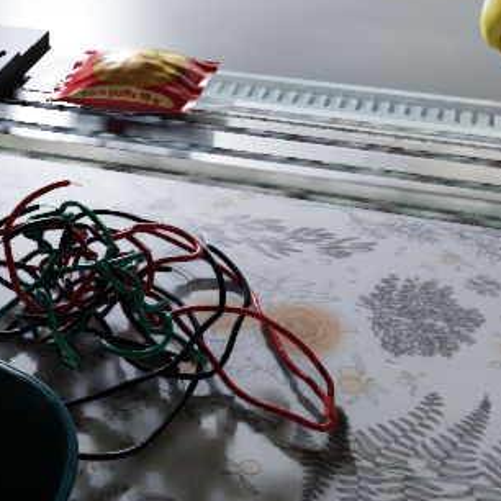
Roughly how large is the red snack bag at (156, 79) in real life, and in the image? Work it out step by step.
Physical size ≈ 10.4 cm
Opposite edges: (63, 79), (209, 79)
Size in pixels = 209 - 63 = 146 px
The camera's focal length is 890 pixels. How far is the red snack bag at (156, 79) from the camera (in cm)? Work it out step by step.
Distance = focal length · physical size / size in pixels = 890 · 10.4 / 146 = 63.4 cm
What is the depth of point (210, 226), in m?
0.506
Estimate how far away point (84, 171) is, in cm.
55.8
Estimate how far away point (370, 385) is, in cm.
40.1
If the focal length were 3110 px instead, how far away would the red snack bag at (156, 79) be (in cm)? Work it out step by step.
Distance = focal length · physical size / size in pixels = 3110 · 10.4 / 146 = 221.5 cm
